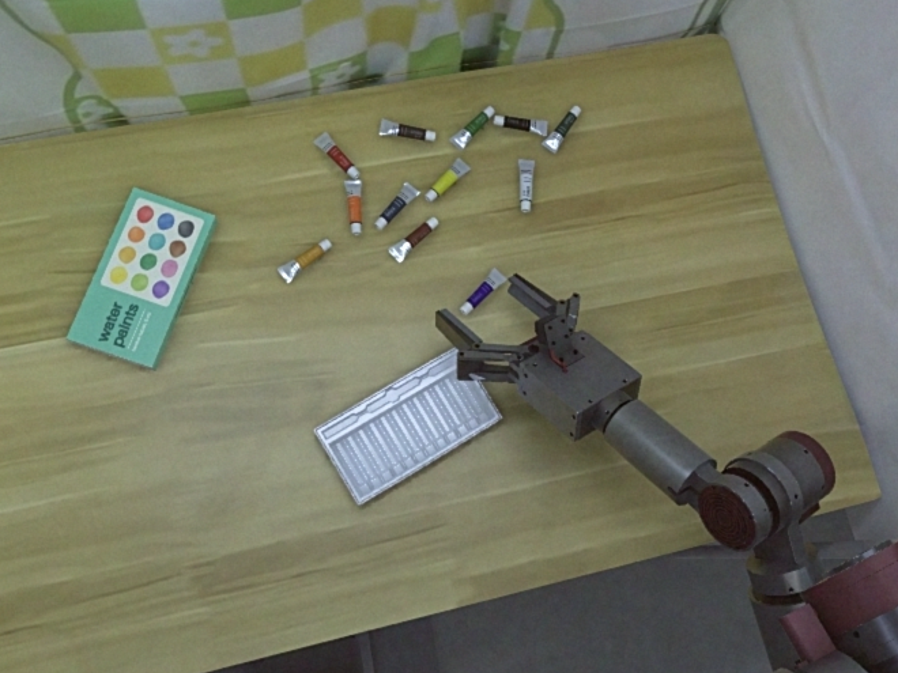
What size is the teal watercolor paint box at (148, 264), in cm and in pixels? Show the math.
Physical size: about 18.1 cm
Edges: (110, 355), (175, 201)
Size in the image = sqrt((175 - 110)^2 + (355 - 201)^2) = 167 px
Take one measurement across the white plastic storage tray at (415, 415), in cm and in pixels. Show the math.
Physical size: about 9.3 cm
Edges: (386, 387), (430, 462)
Size in the image = sqrt((430 - 386)^2 + (462 - 387)^2) = 87 px
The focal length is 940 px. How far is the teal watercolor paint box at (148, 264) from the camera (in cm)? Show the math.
Depth = focal length * physical size / size in the image = 940 * 18.1 / 167 = 101.9 cm
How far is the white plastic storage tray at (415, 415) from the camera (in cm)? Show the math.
Depth = focal length * physical size / size in the image = 940 * 9.3 / 87 = 100.5 cm
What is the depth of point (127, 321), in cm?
98.3
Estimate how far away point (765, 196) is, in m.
1.14
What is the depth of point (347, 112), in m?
1.09
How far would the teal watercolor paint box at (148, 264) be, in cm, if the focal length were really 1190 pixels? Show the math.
Depth = focal length * physical size / size in the image = 1190 * 18.1 / 167 = 129.0 cm
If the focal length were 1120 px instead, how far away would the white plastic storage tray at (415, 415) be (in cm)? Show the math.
Depth = focal length * physical size / size in the image = 1120 * 9.3 / 87 = 119.7 cm
